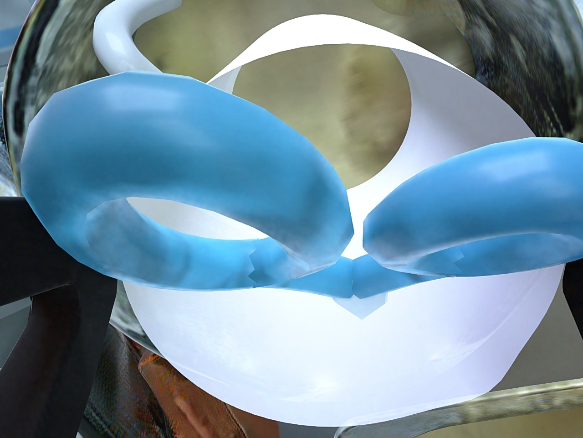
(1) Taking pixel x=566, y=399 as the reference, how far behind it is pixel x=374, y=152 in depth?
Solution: 8.7 cm
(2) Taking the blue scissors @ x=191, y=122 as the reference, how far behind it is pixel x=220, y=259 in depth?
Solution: 5.8 cm
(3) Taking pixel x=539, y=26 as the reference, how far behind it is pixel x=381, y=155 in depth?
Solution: 13.2 cm
